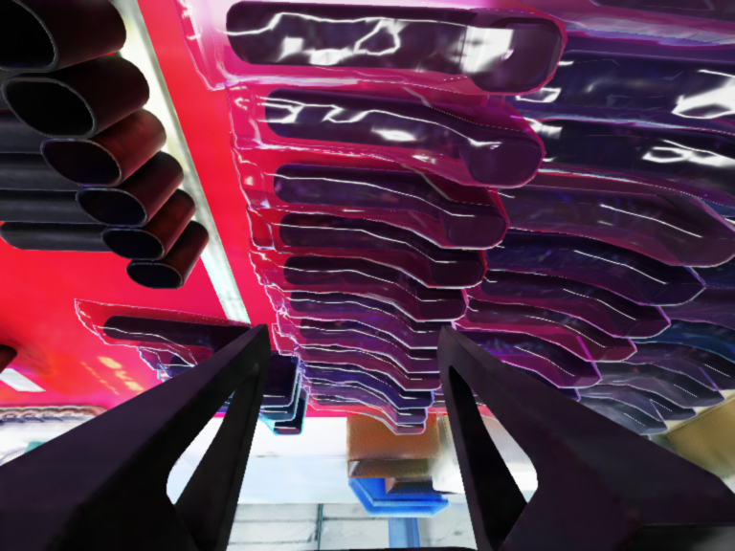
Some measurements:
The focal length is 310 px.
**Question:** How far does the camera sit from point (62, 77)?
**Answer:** about 121 mm

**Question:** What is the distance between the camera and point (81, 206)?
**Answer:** about 158 mm

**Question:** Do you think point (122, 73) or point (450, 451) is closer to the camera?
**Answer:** point (122, 73)

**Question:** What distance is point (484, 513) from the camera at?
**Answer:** about 83 mm

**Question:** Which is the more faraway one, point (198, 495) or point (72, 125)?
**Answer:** point (72, 125)

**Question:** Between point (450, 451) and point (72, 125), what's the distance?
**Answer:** about 487 mm

